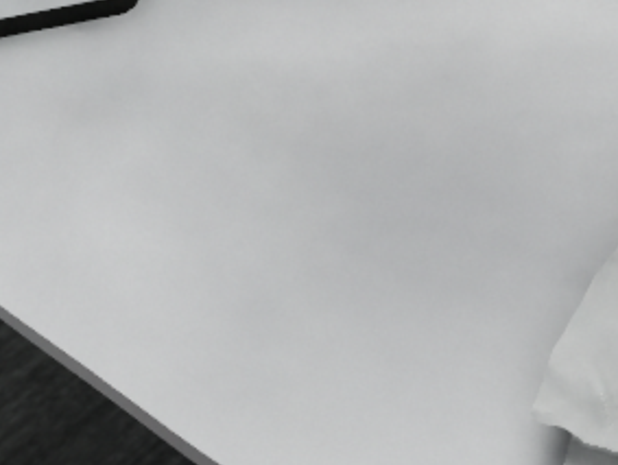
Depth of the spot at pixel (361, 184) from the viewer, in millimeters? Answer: I'd say 353 millimetres.
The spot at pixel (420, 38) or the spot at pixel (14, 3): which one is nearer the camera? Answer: The spot at pixel (420, 38) is closer to the camera.
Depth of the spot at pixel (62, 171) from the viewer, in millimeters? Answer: I'd estimate 391 millimetres.
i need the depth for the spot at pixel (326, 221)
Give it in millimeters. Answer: Looks like 347 millimetres.
